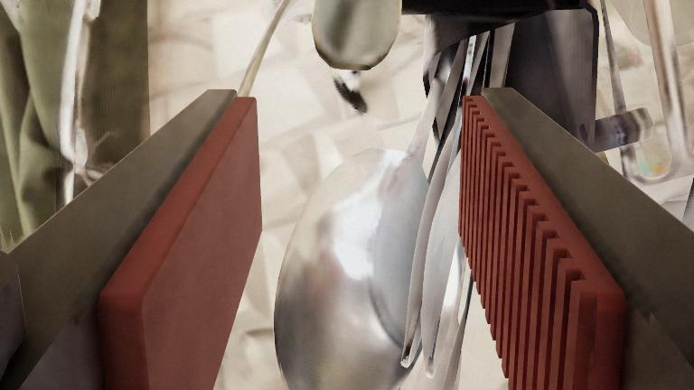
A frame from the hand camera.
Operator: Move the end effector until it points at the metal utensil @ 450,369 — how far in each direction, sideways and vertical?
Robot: right: 1.5 in, down: 5.4 in
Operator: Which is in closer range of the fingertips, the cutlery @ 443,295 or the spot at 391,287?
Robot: the cutlery @ 443,295
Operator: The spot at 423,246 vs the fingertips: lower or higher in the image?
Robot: lower
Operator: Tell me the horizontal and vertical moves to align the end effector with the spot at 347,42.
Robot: left: 0.1 in, up: 0.6 in
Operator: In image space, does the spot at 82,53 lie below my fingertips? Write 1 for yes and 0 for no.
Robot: 0
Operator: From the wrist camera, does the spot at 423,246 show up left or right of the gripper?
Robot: right
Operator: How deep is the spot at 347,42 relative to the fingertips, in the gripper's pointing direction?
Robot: about 1.2 in
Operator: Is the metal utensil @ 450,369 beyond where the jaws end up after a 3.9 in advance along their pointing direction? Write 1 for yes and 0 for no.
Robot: 1
